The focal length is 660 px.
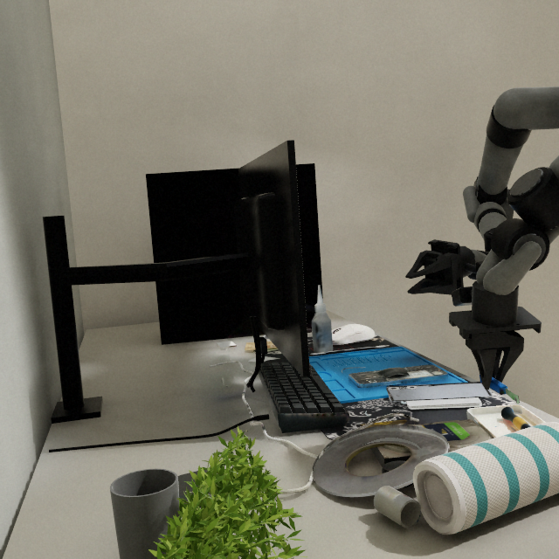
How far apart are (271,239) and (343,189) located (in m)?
1.137

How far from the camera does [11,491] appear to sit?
750mm

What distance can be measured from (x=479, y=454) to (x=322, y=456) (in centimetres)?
23.3

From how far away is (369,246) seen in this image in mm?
2126

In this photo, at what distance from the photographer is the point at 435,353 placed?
2.213 metres

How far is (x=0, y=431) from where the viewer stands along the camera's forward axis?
721 millimetres

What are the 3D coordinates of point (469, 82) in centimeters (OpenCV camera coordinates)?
(62.4, -64.7, 215.1)

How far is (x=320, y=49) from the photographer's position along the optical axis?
203.0 cm

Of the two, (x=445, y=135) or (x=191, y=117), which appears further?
(x=445, y=135)

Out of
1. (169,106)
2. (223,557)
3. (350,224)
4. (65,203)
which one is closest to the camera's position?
(223,557)

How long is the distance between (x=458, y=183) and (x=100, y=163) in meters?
1.148

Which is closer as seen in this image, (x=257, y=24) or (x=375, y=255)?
(x=257, y=24)

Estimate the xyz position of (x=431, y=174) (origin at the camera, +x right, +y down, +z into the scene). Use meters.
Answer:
(0.497, -0.345, 2.150)

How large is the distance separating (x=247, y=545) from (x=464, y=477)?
235 millimetres

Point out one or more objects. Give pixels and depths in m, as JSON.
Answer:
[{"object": "disassembled phone", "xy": [356, 379], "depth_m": 1.147}, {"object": "striped cylindrical speaker", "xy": [525, 479], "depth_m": 0.630}, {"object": "green plant", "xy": [243, 482], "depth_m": 0.541}, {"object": "short grey tube", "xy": [393, 500], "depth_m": 0.647}, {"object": "black keyboard", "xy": [320, 407], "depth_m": 0.934}]

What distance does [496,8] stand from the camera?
84.60 inches

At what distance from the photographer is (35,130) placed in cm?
127.1

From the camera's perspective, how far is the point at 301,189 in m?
1.639
